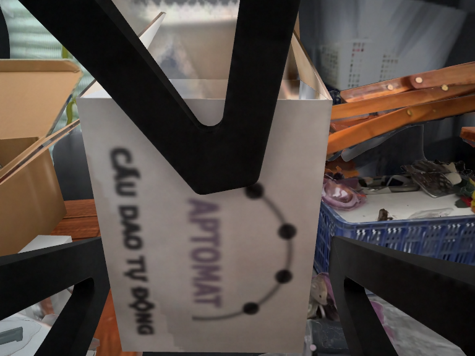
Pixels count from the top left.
Would the point at (52, 114) remain out ahead of the end effector after it moves 50 cm forward?
A. No
B. Yes
A. No
How far must the end effector travel sideways and vertically to aim directly at the point at (214, 57)?
A. left by 0 cm, down by 6 cm
B. left by 0 cm, up by 6 cm
B. left by 0 cm, up by 6 cm
What's the forward offset of the point at (26, 186) from the fingertips along the tool axis?
A. 8 cm
B. 26 cm
C. 12 cm
D. 18 cm
D. 18 cm
left or right for the point at (52, 114)
A. left
B. right
A. left
From the hand camera, give the point at (52, 114)'s vertical offset from the gripper centerline.
up by 1 cm
Which way is the point at (26, 186) from the gripper, left or right?
A. right
B. left
B. left
